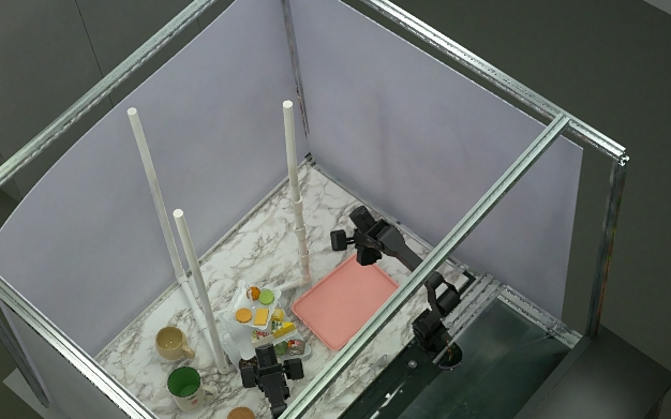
Prompt: hey which is further back, pixel 441,39 or pixel 77,23
Response: pixel 77,23

Prompt: Compare the depth of pixel 215,302 and pixel 60,117; which is closer to the camera?
Response: pixel 60,117

Prompt: What's the distance from my viewpoint to the yellow cake slice at 277,327? In meters, please.
Response: approx. 4.19 m

Prompt: Depth reading at the tan mug at 166,346? In meters, please.
Response: approx. 4.38 m

Prompt: Compute the depth of pixel 432,373 in camera coordinates. In meters, please.
Response: approx. 4.27 m

Prompt: How far is pixel 249,380 from where the picture was taken? In meters, please.
Response: approx. 4.14 m

